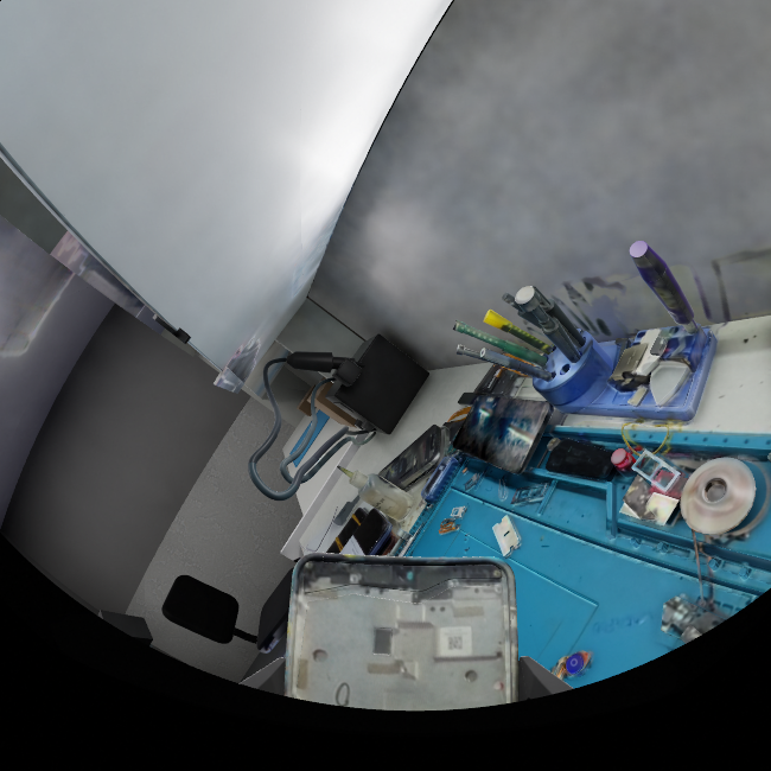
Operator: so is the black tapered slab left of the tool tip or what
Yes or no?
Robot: no
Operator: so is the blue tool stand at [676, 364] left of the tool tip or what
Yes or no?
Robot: no
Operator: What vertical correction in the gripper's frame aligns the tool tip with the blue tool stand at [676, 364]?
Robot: up: 4.0 inches
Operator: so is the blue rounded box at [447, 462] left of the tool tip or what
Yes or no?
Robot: no
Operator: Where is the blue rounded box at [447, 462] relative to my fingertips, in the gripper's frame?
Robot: right: 1.7 inches, down: 0.9 inches, forward: 14.4 inches
